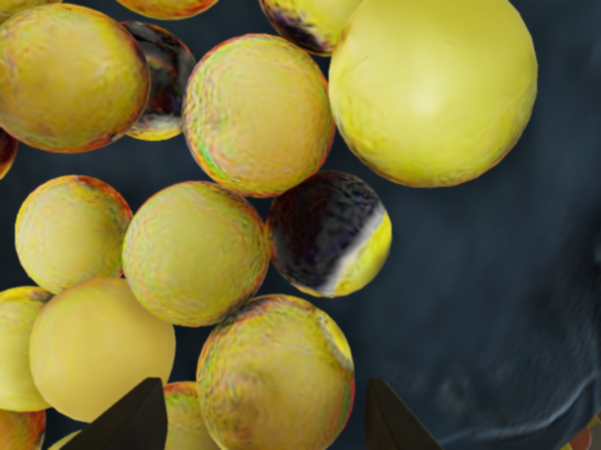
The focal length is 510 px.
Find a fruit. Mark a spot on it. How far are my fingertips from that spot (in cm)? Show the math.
Where the fingertips would meet: at (265, 399), depth ≈ 10.7 cm
Fruit: at (248, 360), depth ≈ 9.9 cm
Ahead = object depth − fingertip depth = 9.9 − 10.7 = -0.8 cm
Right of the fingertips ≈ -0.3 cm
Down from the fingertips ≈ -1.0 cm
Total distance = √(ahead² + right² + down²) = √((-0.8)² + (-0.3)² + (-1.0)²) = 1.3 cm
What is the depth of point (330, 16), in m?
0.095
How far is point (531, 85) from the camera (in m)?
0.083
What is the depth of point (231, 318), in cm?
10.9
